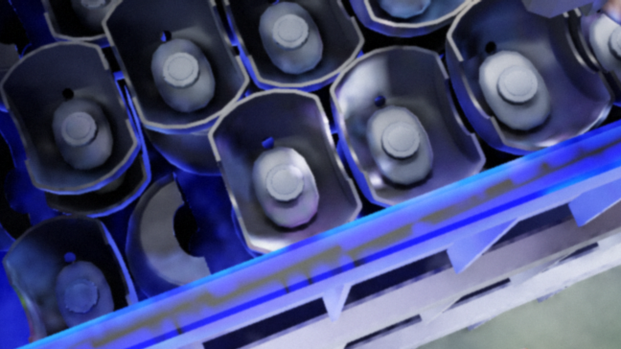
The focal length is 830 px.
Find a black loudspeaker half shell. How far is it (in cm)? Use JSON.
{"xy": [316, 192], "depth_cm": 42.7}
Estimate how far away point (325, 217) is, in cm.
42.5
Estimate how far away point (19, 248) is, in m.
0.461
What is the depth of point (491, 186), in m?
0.330
